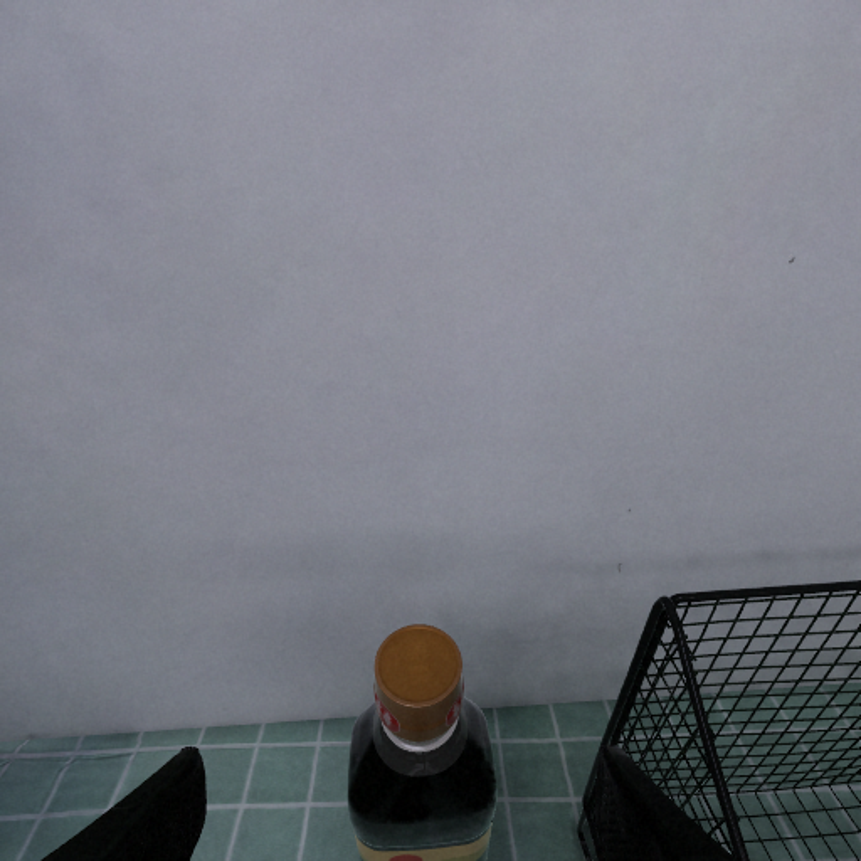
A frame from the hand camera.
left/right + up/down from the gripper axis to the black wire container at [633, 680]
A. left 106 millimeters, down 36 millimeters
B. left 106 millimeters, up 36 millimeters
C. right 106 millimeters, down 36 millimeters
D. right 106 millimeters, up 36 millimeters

C

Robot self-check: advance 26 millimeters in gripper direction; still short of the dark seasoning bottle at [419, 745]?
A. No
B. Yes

B

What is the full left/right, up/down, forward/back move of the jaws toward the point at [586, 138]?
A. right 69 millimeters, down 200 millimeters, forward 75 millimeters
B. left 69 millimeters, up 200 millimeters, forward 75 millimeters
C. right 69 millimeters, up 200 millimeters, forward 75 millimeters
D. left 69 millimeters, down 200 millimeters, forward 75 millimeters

C

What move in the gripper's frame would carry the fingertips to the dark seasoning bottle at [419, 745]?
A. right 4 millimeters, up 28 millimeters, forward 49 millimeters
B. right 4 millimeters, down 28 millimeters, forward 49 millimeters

B

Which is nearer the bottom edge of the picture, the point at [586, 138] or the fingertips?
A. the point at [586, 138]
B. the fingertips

B

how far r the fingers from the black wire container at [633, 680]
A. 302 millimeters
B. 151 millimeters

B

